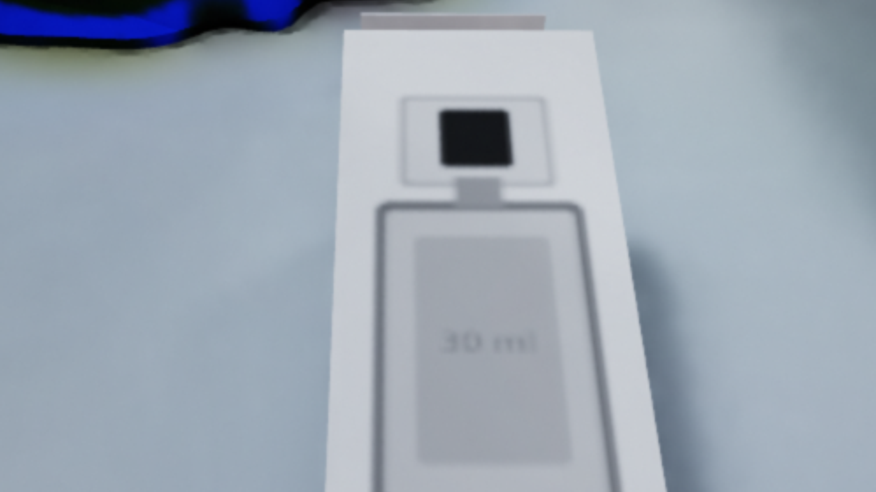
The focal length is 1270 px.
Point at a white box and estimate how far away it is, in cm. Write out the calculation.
Location: (438, 197)
Opposite edges: (332, 317), (638, 317)
Size in pixels = 638 - 332 = 306 px
Physical size ≈ 4.1 cm
Depth = focal length * physical size / size in pixels = 1270 * 4.1 / 306 = 17.0 cm
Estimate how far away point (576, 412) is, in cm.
16.0
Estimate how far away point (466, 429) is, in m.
0.16
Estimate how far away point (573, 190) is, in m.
0.19
